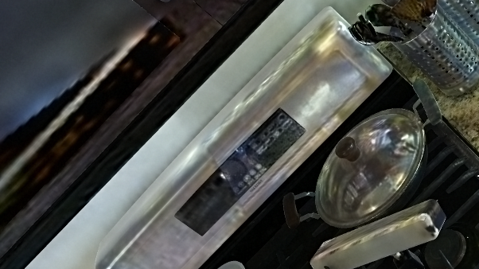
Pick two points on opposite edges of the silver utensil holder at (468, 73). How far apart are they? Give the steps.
Physical size ≈ 11.7 cm
Edges: (419, 69), (461, 27)
Size in pixels = √((461 − 419)² + (69 − 27)²) = 59 px
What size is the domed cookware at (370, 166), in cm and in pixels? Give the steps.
Physical size ≈ 27.0 cm
Edges: (320, 217), (419, 119)
Size in pixels = √((419 − 320)² + (217 − 119)²) = 139 px
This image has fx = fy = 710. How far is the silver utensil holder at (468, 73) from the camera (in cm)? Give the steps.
Depth = focal length × physical size / size in pixels = 710 × 11.7 / 59 = 140.8 cm
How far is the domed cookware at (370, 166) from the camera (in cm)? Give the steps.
Depth = focal length × physical size / size in pixels = 710 × 27.0 / 139 = 137.9 cm
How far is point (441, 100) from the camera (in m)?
1.506
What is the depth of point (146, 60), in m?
1.088
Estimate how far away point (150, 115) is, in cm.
113.4
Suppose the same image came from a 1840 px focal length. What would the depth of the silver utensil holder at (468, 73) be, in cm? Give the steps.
Depth = focal length × physical size / size in pixels = 1840 × 11.7 / 59 = 364.9 cm
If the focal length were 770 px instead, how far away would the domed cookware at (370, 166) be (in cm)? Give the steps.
Depth = focal length × physical size / size in pixels = 770 × 27.0 / 139 = 149.6 cm
